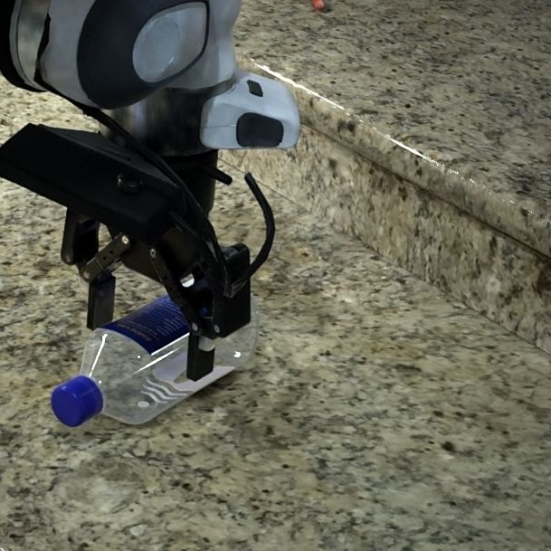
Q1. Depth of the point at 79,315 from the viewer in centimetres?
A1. Roughly 141 centimeters.

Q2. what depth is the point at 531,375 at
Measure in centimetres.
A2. Roughly 139 centimeters.

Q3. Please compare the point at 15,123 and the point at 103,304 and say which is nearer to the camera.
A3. The point at 103,304.

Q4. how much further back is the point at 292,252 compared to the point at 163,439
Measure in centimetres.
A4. Roughly 26 centimeters.

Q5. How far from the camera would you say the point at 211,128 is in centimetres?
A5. Roughly 117 centimeters.

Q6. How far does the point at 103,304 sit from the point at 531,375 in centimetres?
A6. Roughly 33 centimeters.

